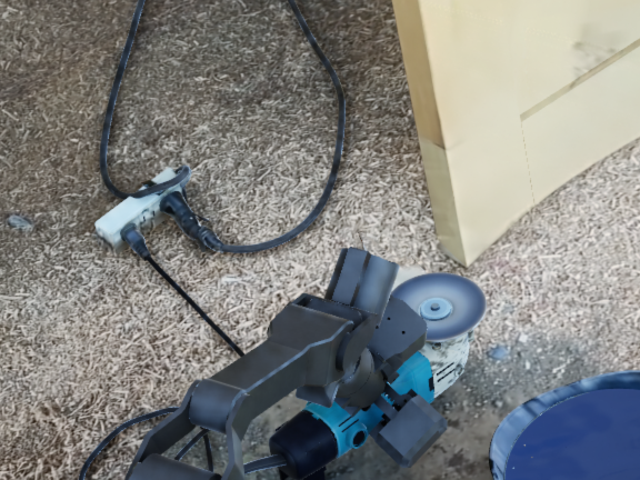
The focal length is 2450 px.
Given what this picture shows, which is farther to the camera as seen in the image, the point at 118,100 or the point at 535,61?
the point at 118,100

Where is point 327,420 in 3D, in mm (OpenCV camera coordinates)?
(7, 174, 2354)

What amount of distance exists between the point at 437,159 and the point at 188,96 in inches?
16.12

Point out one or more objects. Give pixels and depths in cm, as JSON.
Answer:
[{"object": "black electrical plug", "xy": [206, 233], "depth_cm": 260.4}, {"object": "black extension cord", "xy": [319, 53], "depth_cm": 281.5}]

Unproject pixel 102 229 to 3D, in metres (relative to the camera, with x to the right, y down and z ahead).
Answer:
(-0.232, -0.011, 2.613)

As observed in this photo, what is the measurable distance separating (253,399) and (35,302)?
0.598 metres

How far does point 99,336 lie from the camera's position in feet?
8.326

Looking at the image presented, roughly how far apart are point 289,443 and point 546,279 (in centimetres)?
37.1

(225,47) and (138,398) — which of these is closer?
(138,398)

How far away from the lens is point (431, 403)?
8.086 feet

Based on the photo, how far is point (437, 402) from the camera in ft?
8.088

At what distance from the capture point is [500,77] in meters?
2.496

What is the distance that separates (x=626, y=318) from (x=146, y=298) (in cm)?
50.0

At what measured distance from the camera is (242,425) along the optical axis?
2025mm

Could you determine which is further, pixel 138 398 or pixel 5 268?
pixel 5 268

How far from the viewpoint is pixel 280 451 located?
2.348 meters

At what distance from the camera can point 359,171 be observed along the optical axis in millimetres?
2646

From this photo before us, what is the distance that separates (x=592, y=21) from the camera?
2.575m
